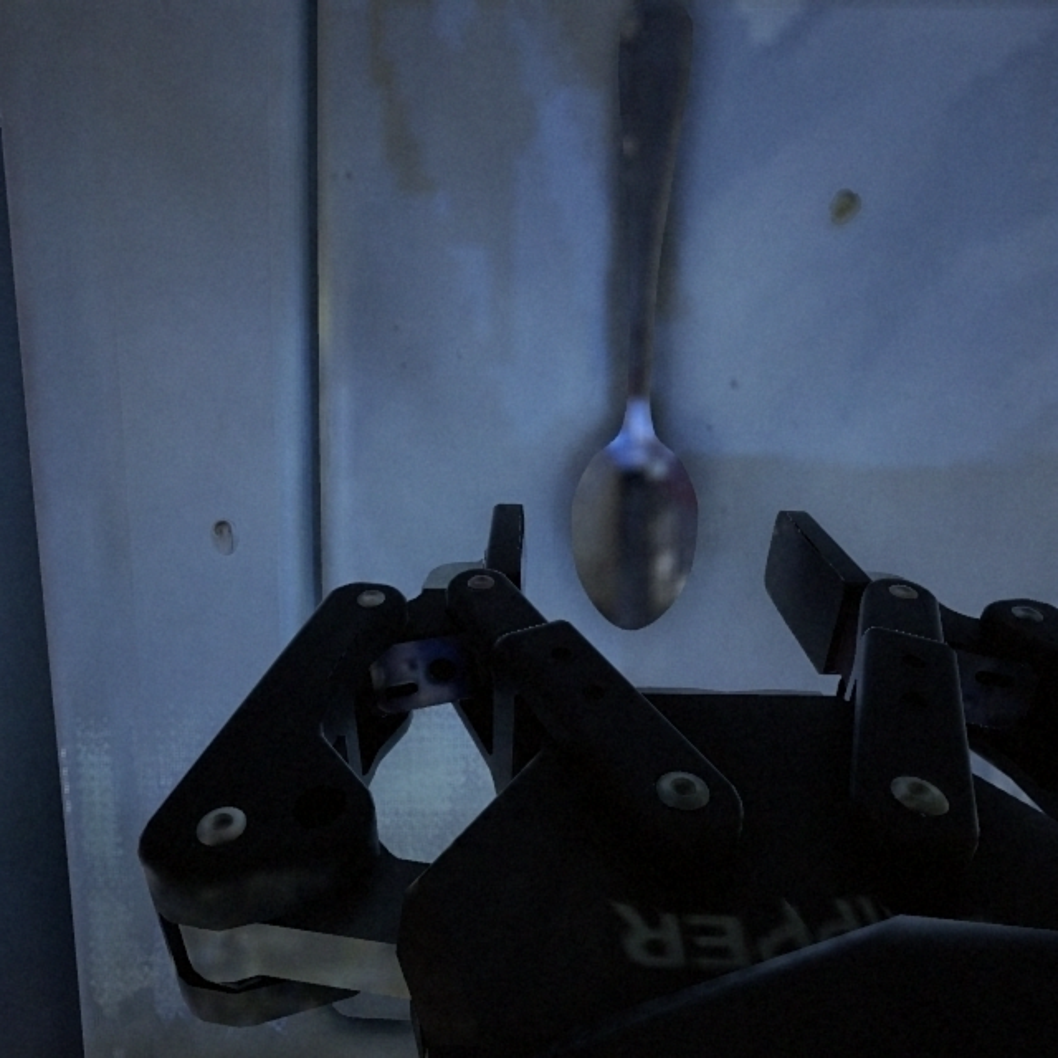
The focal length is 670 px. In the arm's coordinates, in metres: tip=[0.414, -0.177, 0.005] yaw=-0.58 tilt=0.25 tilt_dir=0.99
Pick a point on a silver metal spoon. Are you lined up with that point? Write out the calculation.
Silver metal spoon: pixel (637, 571)
Spot straight below the gripper: (628, 514)
Gap right in the image ≈ 0.003 m
Gap up in the image ≈ -0.015 m
Image right, in the arm's axes = (cos(yaw), sin(yaw)) = (cos(-0.58), sin(-0.58)) = (0.836, -0.548)
Image up, in the arm's axes = (-sin(yaw), cos(yaw)) = (0.548, 0.836)
Move = gap right × image right + gap up × image up = 0.003 × (0.836, -0.548) + (-0.015) × (0.548, 0.836) = (-0.006, -0.014) m
Goal = tip + move = (0.414, -0.177) + (-0.006, -0.014) = (0.408, -0.191) m
Distance to move = √((-0.006)² + (-0.014)²) = 0.015 m
Lined up (within 0.02 m)? 0.015 < 0.02, so yes
